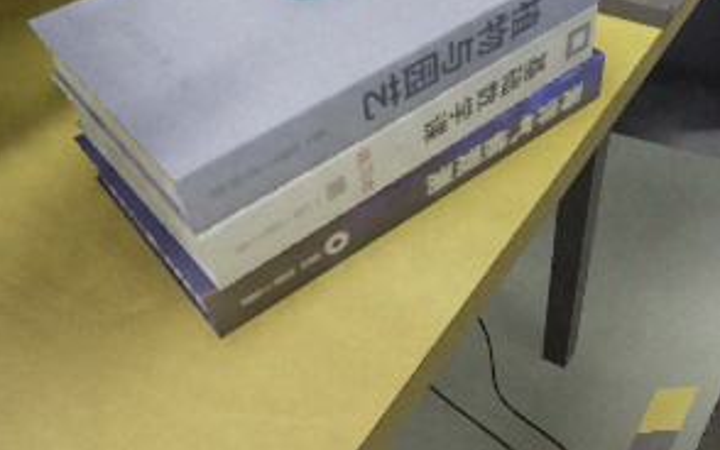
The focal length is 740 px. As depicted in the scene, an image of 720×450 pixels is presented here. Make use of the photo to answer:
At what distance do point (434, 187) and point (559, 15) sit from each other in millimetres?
110

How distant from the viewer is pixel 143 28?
0.368 m

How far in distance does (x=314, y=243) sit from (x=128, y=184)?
0.107 metres

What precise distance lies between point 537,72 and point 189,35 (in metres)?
0.180

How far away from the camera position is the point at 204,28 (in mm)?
361

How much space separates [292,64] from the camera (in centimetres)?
33.1

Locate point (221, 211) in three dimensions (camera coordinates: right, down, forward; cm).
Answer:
(-5.7, -0.6, 31.1)

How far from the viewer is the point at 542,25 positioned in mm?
374

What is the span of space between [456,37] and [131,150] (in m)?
0.158

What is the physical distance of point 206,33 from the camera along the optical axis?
0.358 meters

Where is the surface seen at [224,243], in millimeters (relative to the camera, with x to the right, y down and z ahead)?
(-57, 8, 319)

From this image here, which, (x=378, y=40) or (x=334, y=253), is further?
(x=334, y=253)

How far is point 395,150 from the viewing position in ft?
1.167

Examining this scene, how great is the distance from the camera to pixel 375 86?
1.068 ft

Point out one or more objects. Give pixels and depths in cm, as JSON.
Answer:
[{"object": "lilac grey book", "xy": [194, 81], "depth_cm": 33.1}, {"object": "white book", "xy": [238, 238], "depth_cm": 32.3}, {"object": "dark book", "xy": [221, 306], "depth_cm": 34.4}]

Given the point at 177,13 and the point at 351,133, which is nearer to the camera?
the point at 351,133

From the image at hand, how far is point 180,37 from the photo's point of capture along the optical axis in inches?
14.09

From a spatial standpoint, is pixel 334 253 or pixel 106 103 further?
pixel 334 253
